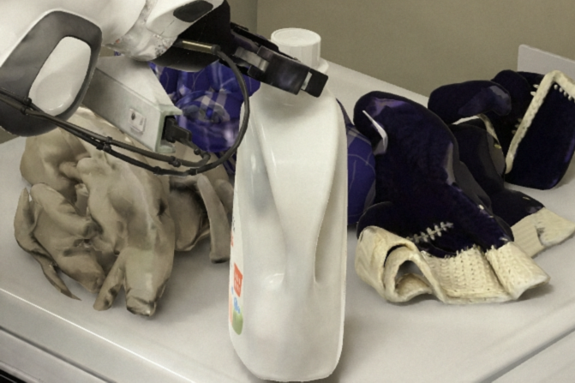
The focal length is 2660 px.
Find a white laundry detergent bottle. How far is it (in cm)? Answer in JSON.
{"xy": [290, 218], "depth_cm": 228.5}
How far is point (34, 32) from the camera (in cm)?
211.4
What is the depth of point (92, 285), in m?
2.527
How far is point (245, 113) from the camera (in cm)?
215.1
